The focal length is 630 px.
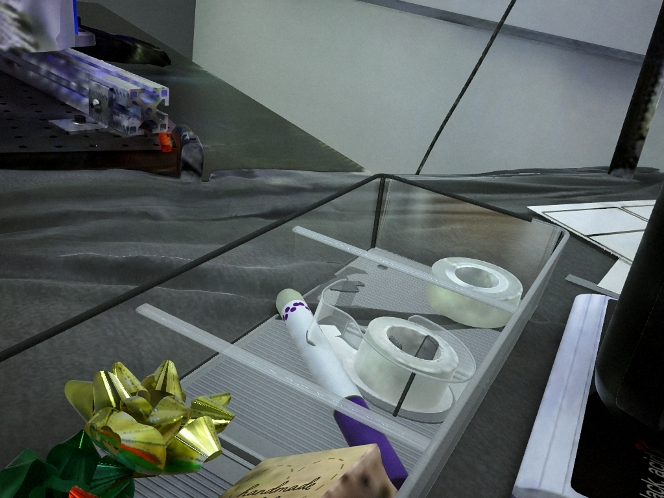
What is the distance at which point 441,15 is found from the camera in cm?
110.7

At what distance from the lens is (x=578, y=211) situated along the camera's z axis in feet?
1.892

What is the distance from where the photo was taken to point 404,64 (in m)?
1.208

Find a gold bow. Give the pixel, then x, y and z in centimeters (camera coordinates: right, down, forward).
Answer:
[115,410], at (-6.4, 4.8, 18.5)

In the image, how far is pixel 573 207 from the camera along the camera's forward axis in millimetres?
584

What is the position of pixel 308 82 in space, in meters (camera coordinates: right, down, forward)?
(-0.057, -0.403, 1.526)

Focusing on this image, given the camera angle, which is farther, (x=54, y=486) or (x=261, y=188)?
(x=261, y=188)

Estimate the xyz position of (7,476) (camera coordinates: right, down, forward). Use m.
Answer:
(-0.096, 0.067, 0.186)

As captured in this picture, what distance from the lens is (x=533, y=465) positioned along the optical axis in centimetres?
24.7

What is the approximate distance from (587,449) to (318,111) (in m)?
1.315

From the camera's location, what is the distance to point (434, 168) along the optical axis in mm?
1160

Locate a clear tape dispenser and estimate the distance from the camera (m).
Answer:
(434, 370), 0.265 m

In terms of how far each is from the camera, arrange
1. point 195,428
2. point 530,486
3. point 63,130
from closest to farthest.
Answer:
point 195,428 < point 530,486 < point 63,130

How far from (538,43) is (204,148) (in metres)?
0.590

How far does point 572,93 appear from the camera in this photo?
894mm

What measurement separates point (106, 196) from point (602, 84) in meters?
0.700

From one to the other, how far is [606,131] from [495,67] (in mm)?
235

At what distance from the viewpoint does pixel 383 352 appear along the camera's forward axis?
0.876ft
